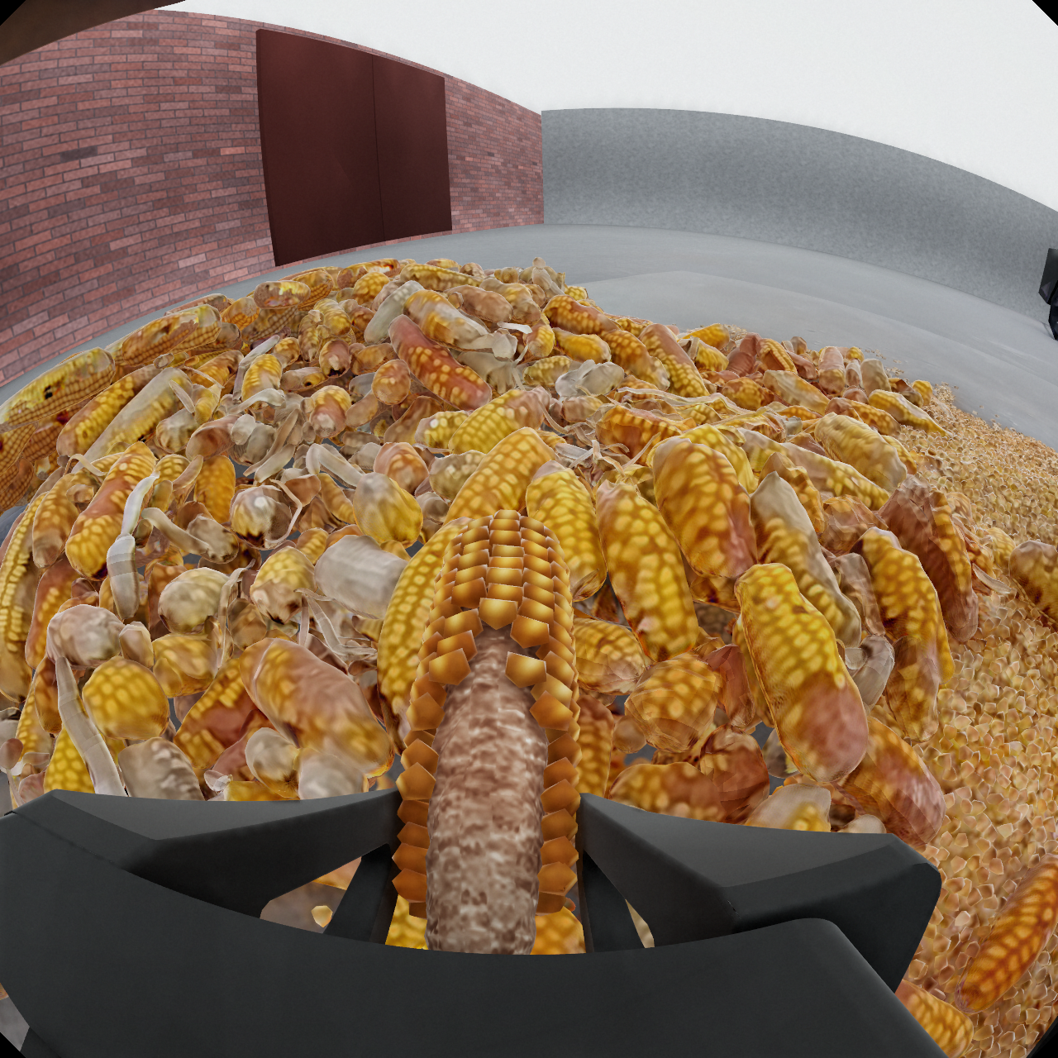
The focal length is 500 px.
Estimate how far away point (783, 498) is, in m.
0.189
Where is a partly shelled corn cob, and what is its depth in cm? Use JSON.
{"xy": [470, 684], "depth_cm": 10.0}
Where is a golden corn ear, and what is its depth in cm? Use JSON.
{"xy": [666, 630], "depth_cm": 19.0}
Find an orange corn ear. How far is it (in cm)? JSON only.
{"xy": [698, 485], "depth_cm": 19.2}
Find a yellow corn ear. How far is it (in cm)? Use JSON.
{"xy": [768, 602], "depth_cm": 15.2}
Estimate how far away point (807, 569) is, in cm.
17.5
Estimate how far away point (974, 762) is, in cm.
14.1
